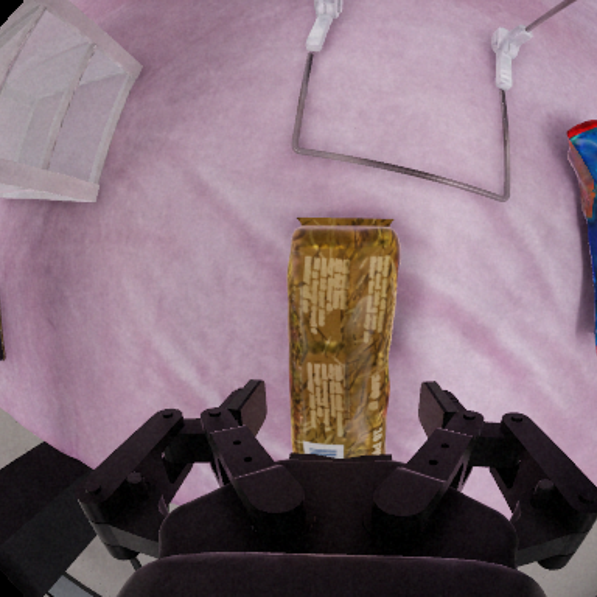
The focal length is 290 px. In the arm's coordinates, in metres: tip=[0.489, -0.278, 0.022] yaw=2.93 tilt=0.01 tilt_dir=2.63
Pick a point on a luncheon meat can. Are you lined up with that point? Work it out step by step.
Luncheon meat can: at (0, 331)
Where the gripper would land: (342, 370)
Offset right in the image ~ -0.427 m
Offset up in the image ~ 0.003 m
Image right, in the arm's axes = (cos(yaw), sin(yaw)) = (cos(2.93), sin(2.93)) = (-0.978, 0.210)
Image up, in the arm's axes = (-sin(yaw), cos(yaw)) = (-0.210, -0.978)
Move = offset right * image right + offset up * image up = -0.427 * (-0.978, 0.210) + 0.003 * (-0.210, -0.978) = (0.417, -0.093) m
New position = tip + move = (0.489, -0.278) + (0.417, -0.093) = (0.906, -0.371) m
Distance to move = sqrt(0.417**2 + (-0.093)**2) = 0.427 m
Lined up (within 0.02 m)? 0.427 >= 0.02, so no
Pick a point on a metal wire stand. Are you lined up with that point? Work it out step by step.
Metal wire stand: at (512, 41)
Where the gripper would land: (342, 370)
Offset right in the image ~ 0.131 m
Offset up in the image ~ 0.246 m
Image right, in the arm's axes = (cos(yaw), sin(yaw)) = (cos(2.93), sin(2.93)) = (-0.978, 0.210)
Image up, in the arm's axes = (-sin(yaw), cos(yaw)) = (-0.210, -0.978)
Move = offset right * image right + offset up * image up = 0.131 * (-0.978, 0.210) + 0.246 * (-0.210, -0.978) = (-0.180, -0.213) m
New position = tip + move = (0.489, -0.278) + (-0.180, -0.213) = (0.309, -0.491) m
Distance to move = sqrt((-0.180)**2 + (-0.213)**2) = 0.279 m
Lined up (within 0.02 m)? 0.279 >= 0.02, so no
